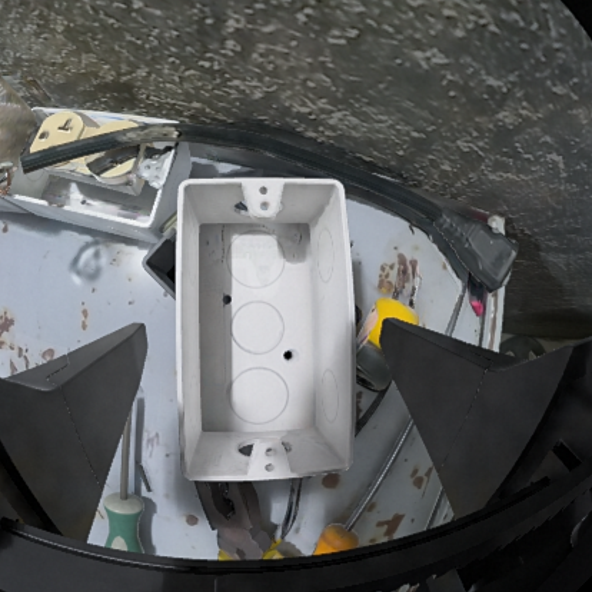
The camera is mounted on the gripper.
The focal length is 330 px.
| the white wall box seen at [242, 258] ↔ the black cord seen at [484, 259] distance | 0.140 meters |
| pixel [160, 544] ↔ the orange screwdriver seen at [349, 539] distance | 0.126 meters |
| pixel [102, 139] ↔ pixel [415, 388] distance | 0.158 meters |
| pixel [431, 546] ↔ pixel [137, 435] distance | 0.195 meters |
| pixel [150, 352] ↔ pixel [172, 342] distance | 0.015 meters |
